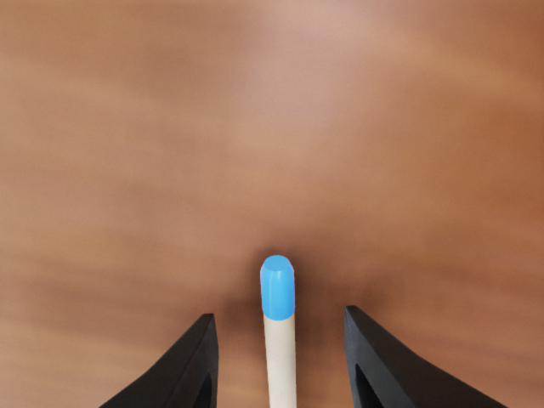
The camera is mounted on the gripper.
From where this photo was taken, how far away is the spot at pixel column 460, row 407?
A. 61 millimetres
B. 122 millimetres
A
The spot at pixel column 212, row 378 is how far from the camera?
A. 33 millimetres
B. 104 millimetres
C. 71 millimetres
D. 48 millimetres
B
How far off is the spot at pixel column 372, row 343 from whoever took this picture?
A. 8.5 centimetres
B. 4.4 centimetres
A
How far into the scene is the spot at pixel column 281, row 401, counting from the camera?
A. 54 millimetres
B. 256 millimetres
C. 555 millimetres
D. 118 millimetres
D
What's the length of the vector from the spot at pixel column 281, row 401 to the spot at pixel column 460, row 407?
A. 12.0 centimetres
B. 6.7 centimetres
B
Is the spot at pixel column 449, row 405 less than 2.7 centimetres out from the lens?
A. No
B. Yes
A
